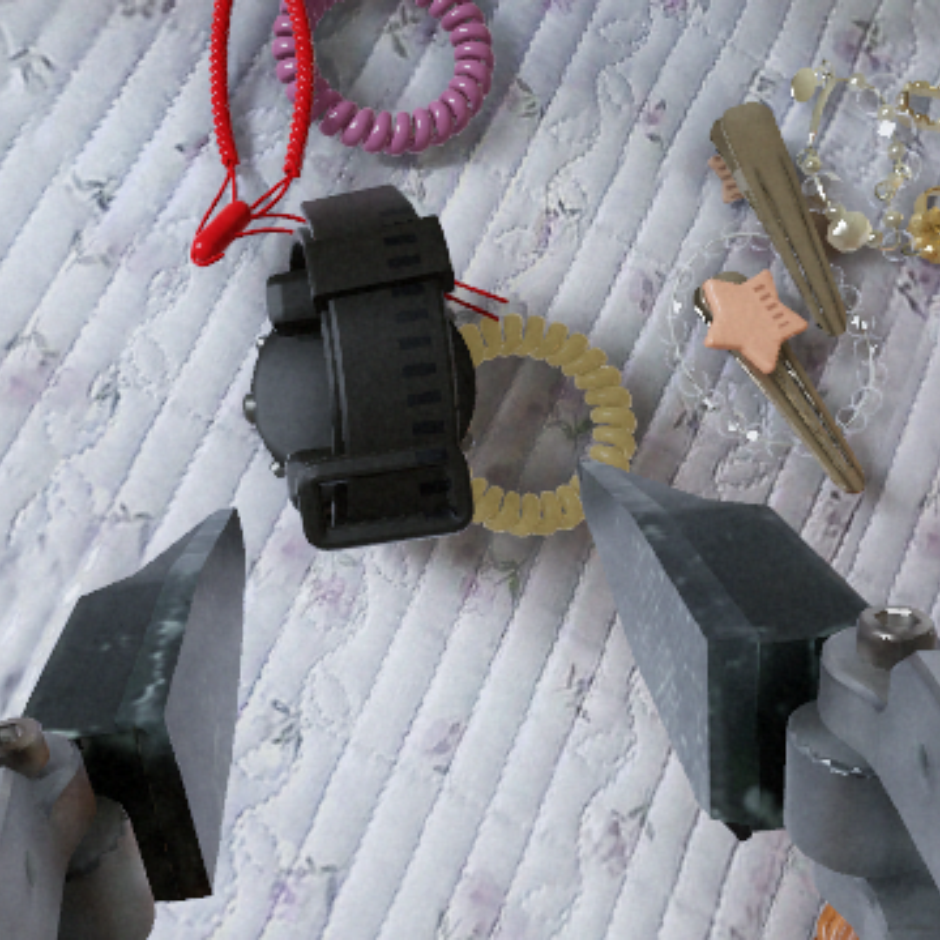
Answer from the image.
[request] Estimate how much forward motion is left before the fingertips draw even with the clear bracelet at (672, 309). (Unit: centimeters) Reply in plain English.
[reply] Along the gripper's pointing direction, the clear bracelet at (672, 309) lies ahead of the fingertips by 10.3 cm.
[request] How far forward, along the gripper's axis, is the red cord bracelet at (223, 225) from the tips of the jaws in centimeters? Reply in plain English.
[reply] The red cord bracelet at (223, 225) lies ahead of the gripper tips, along the gripper axis, by 8.8 cm.
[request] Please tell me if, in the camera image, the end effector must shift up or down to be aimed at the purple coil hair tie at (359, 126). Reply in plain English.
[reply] To point right at the purple coil hair tie at (359, 126), the image-frame shift for the gripper is up.
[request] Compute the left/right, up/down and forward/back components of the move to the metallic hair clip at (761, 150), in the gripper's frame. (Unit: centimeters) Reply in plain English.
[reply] In the gripper's frame, the offset from the fingertips to the metallic hair clip at (761, 150) is 9.5 cm right, 4.4 cm up and 11.9 cm forward.
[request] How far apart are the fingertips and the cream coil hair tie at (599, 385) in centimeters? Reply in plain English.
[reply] Distance from the claw tips to the cream coil hair tie at (599, 385) is estimated at 10.3 cm.
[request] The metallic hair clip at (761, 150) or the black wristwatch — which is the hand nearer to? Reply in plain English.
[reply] Of the metallic hair clip at (761, 150) and the black wristwatch, the one with less distance to the fingertips is the black wristwatch.
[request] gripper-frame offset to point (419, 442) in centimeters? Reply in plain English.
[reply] My fingers reach point (419, 442) once I move 0.4 cm right, 0.0 cm up and 2.7 cm forward.
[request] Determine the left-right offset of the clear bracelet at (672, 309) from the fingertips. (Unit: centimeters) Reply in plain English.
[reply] To be in line with the clear bracelet at (672, 309), the fingertips should slide 7.2 cm right.
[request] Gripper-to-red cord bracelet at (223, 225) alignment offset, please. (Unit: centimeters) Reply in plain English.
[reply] Centering the claw on the red cord bracelet at (223, 225) means moving it 3.5 cm left and 3.0 cm up.
